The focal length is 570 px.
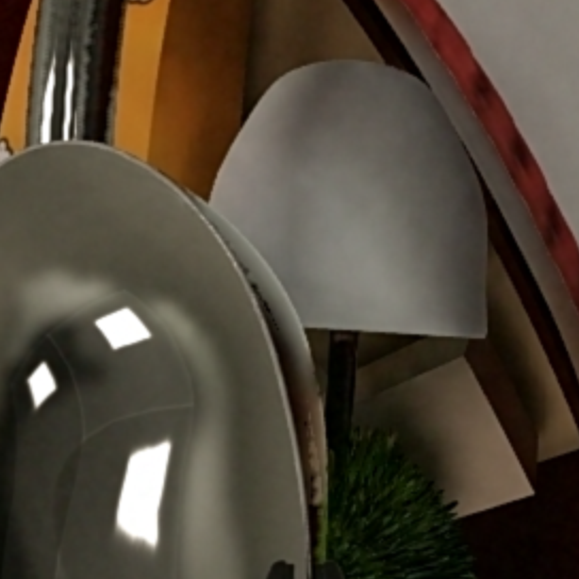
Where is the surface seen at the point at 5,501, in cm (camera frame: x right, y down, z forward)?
(-7.3, 5.0, 12.5)

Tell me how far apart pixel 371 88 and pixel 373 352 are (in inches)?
5.10

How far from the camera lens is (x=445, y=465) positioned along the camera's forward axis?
206mm

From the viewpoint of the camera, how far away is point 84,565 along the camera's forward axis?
12.6 centimetres

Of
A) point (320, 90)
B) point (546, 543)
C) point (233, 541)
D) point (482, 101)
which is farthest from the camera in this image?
point (546, 543)

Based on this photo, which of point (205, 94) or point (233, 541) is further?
point (205, 94)

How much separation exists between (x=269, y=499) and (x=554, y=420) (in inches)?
6.63

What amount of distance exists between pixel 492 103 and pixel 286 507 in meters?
0.087

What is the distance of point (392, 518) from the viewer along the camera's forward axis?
161 mm

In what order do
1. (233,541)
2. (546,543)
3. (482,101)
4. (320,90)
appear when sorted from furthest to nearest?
(546,543)
(320,90)
(233,541)
(482,101)

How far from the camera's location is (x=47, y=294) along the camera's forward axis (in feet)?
0.424

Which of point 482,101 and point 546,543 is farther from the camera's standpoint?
point 546,543

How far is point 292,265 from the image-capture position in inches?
5.89

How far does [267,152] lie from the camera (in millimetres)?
159

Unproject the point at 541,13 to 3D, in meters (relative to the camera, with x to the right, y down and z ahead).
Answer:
(0.109, -0.132, 0.225)

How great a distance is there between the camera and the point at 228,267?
0.114 meters

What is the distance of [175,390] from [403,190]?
78 mm

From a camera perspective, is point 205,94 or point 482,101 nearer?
point 482,101

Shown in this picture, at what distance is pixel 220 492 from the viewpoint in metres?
0.124

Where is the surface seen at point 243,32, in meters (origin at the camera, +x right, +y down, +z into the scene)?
(-0.020, -0.110, 0.228)

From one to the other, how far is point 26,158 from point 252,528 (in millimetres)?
88

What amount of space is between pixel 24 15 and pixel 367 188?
22.8 cm

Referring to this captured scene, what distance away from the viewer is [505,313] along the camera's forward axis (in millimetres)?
226
